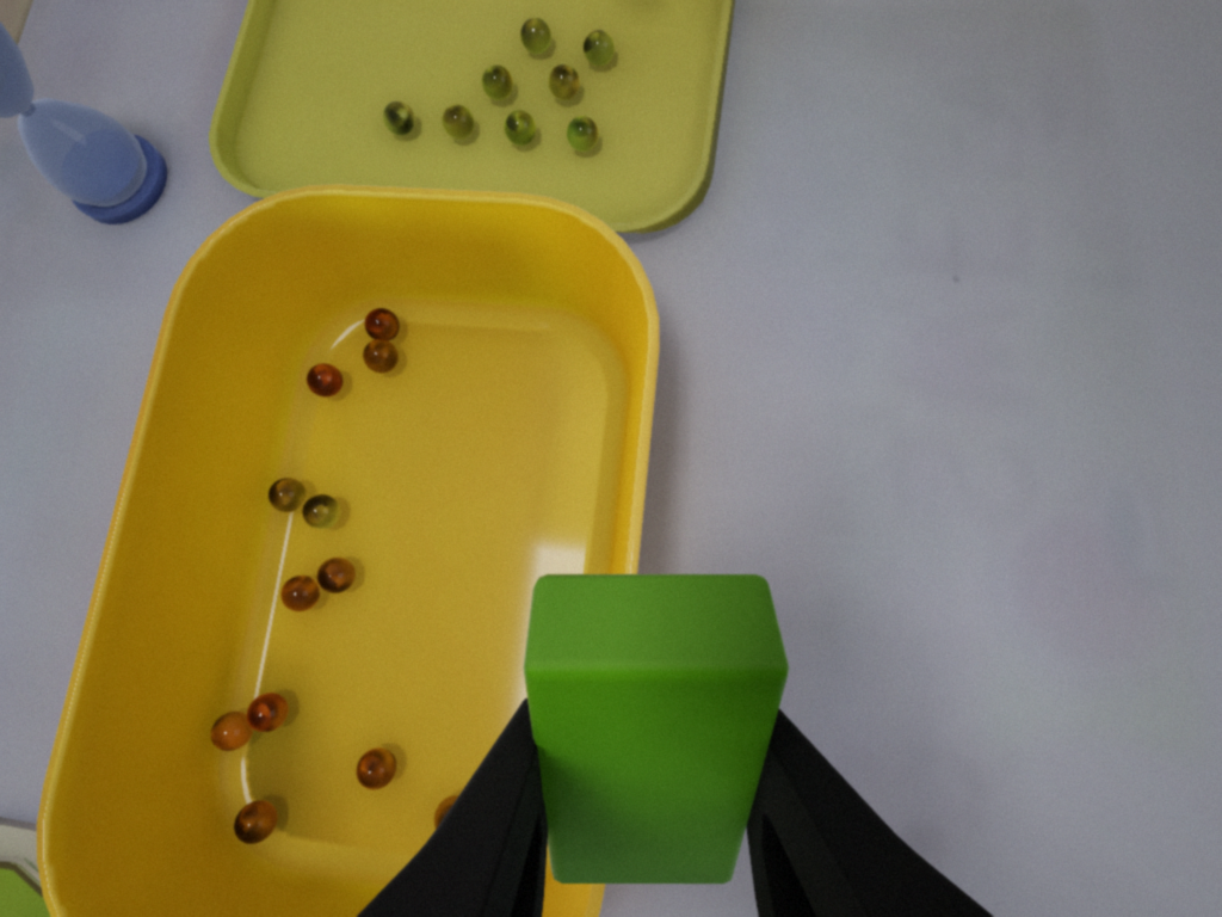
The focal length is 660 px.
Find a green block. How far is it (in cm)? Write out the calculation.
Position in the image: (667, 776)
Opposite edges: (532, 728), (772, 728)
Size in pixels = 772 - 532 = 240 px
True size: about 2.8 cm
Depth = focal length * true size / size in pixels = 660 * 2.8 / 240 = 7.7 cm
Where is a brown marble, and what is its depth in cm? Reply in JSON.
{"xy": [259, 822], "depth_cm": 22.0}
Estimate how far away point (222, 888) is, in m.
0.209
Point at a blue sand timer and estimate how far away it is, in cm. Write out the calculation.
Position in the image: (97, 148)
Opposite edges: (35, 165), (84, 105)
Size in pixels = sqrt((84 - 35)^2 + (165 - 105)^2) = 77 px
True size: about 3.1 cm
Depth = focal length * true size / size in pixels = 660 * 3.1 / 77 = 26.6 cm
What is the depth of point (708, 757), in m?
0.081
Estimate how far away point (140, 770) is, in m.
0.206
